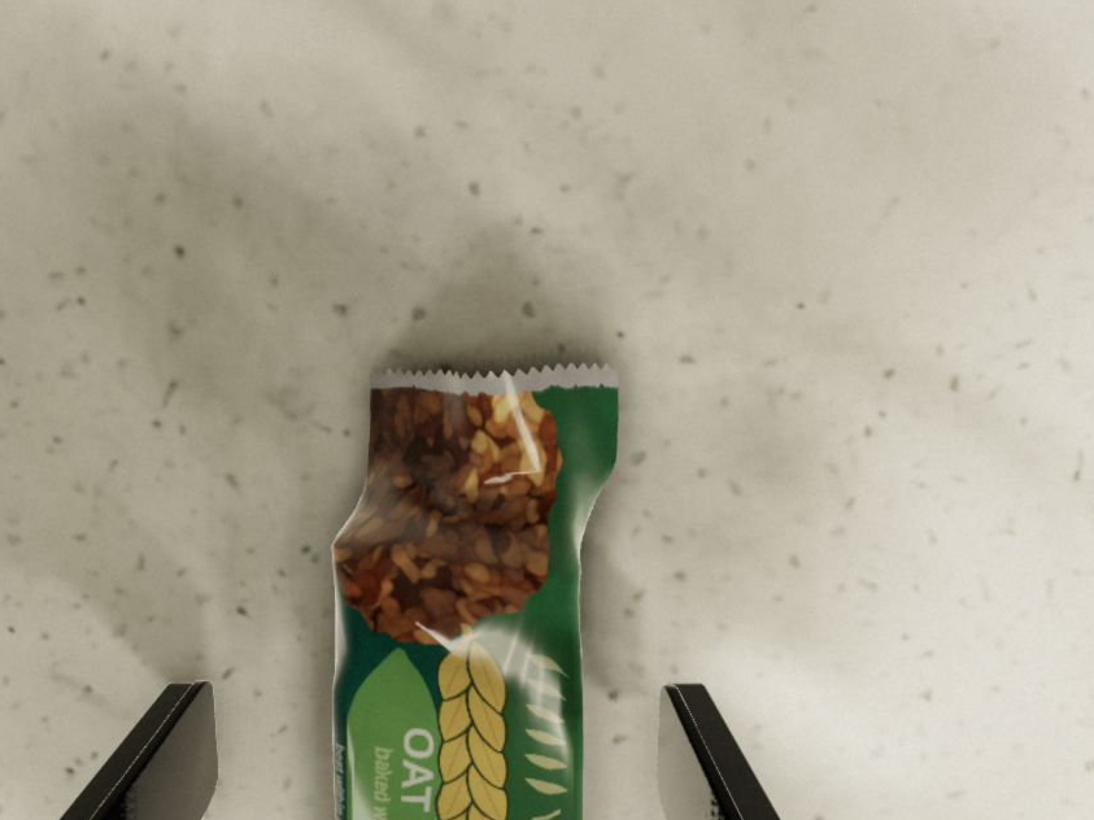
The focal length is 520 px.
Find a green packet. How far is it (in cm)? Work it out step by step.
Location: (491, 487)
Edge pixels: (334, 675), (582, 691)
Size in pixels = sqrt((582 - 334)^2 + (691 - 675)^2) = 249 px
True size ≈ 3.8 cm
Depth = focal length * true size / size in pixels = 520 * 3.8 / 249 = 7.9 cm
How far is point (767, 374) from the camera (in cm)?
9.8
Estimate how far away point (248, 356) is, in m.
0.098
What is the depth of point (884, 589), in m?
0.100
